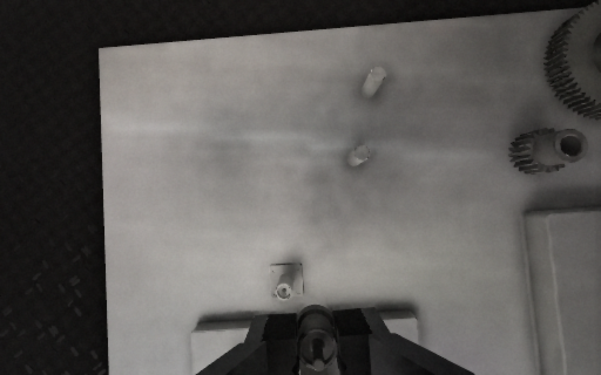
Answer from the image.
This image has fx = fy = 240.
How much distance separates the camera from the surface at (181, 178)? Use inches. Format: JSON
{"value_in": 5.3}

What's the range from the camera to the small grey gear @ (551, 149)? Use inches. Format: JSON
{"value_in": 4.4}

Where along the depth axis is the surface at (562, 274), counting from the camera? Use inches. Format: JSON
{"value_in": 4.5}

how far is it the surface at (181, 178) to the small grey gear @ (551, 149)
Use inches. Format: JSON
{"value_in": 7.3}

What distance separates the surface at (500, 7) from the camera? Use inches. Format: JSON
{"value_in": 5.5}

